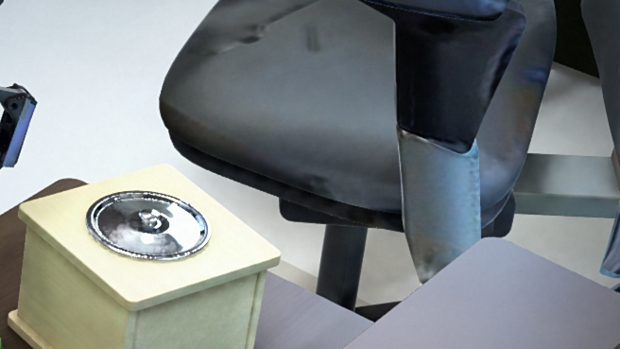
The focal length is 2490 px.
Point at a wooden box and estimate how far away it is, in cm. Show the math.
Location: (200, 341)
Opposite edges: (11, 329), (280, 253)
Size in pixels = √((280 − 11)² + (329 − 253)²) = 280 px
Actual size ≈ 22.5 cm
Distance = focal length × actual size / size in pixels = 2490 × 22.5 / 280 = 200.1 cm
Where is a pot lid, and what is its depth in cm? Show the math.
Location: (174, 231)
Opposite edges: (86, 215), (210, 235)
Size in pixels = √((210 − 86)² + (235 − 215)²) = 126 px
Actual size ≈ 9.7 cm
Distance = focal length × actual size / size in pixels = 2490 × 9.7 / 126 = 191.7 cm
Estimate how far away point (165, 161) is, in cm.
364.2
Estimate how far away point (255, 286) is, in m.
1.926
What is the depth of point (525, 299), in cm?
187.8
